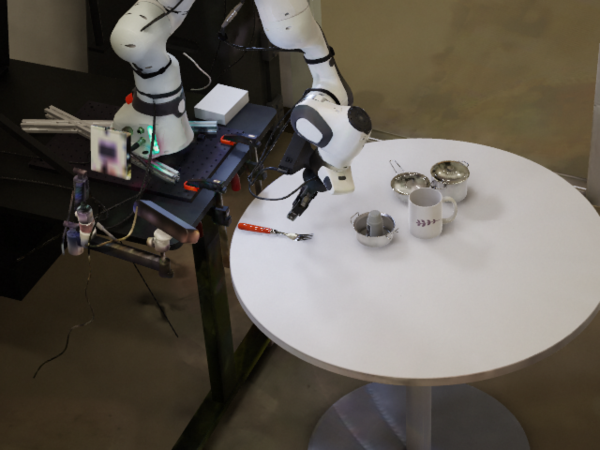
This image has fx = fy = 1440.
Prompt: What's the depth of the low steel pot at (359, 227) in this frame?
a: 1316 cm
b: 352 cm
c: 2546 cm
d: 680 cm
Response: b

Prompt: From the viewpoint of this shot, is the white mug at (422, 220) under 500 cm away?
a: No
b: Yes
Response: b

Prompt: Compute the depth of the fork at (252, 227) in camera coordinates.
a: 692 cm
b: 181 cm
c: 353 cm
Response: c

Prompt: camera to the white box at (223, 112) distance pls
a: 628 cm
b: 370 cm
Response: b

Prompt: The fork at (252, 227) to the white mug at (422, 220), how far?
a: 193 cm
b: 90 cm
c: 42 cm
Response: c

Prompt: What's the camera depth reading for the spot at (174, 404)?
a: 134 cm
b: 412 cm
c: 235 cm
Response: b

